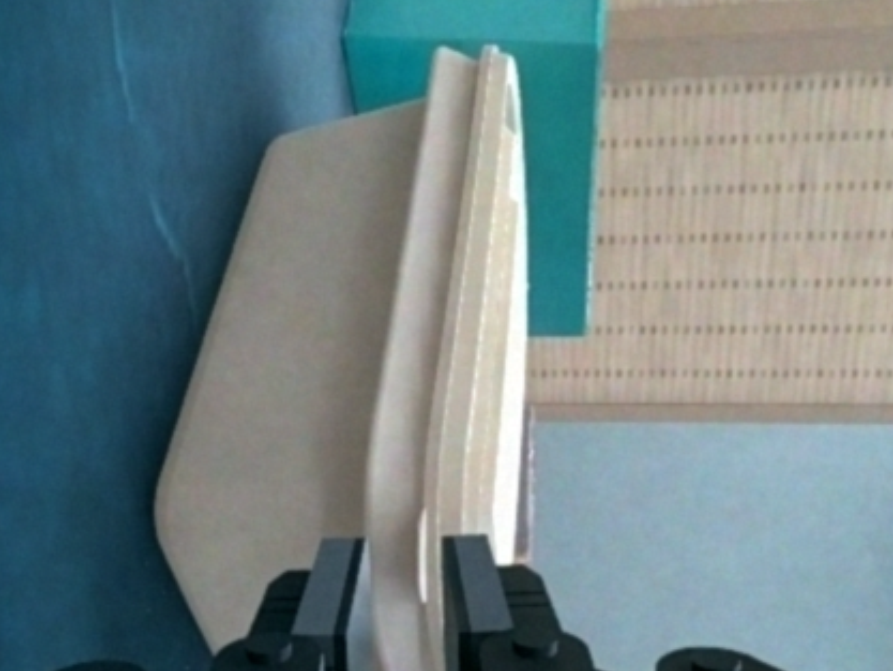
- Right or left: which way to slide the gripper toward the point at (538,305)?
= right
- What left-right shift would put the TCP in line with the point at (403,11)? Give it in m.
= left 0.003
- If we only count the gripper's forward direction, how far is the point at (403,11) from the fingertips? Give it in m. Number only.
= 0.286
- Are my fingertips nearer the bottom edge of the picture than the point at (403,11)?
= yes
